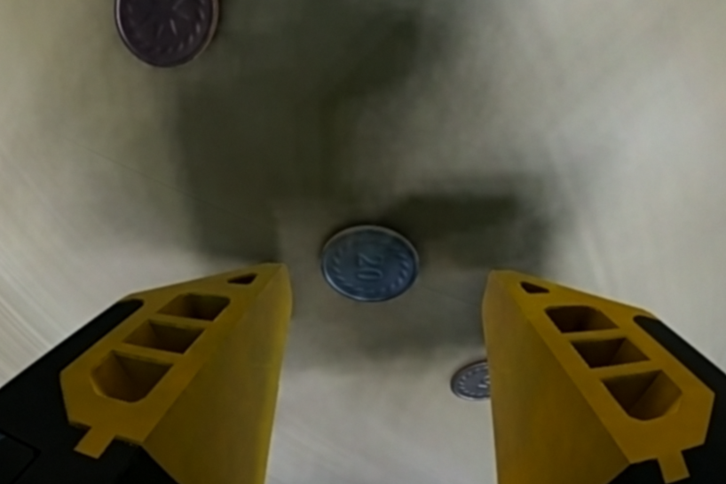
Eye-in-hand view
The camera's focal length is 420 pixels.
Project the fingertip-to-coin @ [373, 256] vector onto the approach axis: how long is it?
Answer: That'd be 0.3in.
